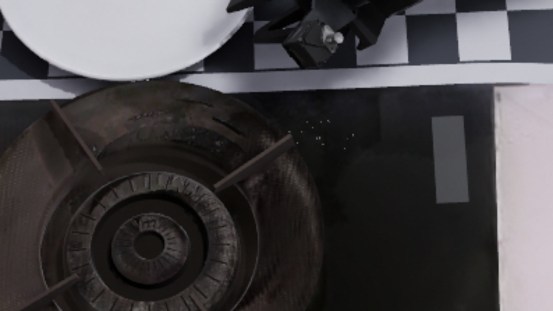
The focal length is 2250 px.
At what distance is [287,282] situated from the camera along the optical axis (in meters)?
1.622

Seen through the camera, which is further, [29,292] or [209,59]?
[209,59]

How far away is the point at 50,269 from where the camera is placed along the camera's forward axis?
1671 mm

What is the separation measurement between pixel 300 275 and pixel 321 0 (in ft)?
0.648

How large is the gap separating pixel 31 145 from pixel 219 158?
14.0 centimetres

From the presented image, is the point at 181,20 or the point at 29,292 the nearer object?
the point at 29,292

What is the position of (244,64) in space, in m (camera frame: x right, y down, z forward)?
(-0.025, -0.070, 1.741)

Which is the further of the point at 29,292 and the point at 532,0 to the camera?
the point at 532,0

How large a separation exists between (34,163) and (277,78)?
0.661 ft

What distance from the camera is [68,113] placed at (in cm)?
168.7

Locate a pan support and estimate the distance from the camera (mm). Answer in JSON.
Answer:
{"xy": [11, 281], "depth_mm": 1634}

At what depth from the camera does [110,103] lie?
169.0cm

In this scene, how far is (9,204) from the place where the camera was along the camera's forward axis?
1659 mm

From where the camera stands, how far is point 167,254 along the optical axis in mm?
1647

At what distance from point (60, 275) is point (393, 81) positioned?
295mm

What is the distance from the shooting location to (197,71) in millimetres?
1739

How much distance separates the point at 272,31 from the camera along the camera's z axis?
1.700 meters

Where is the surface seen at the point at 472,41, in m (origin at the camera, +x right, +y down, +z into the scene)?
(0.152, -0.088, 1.744)
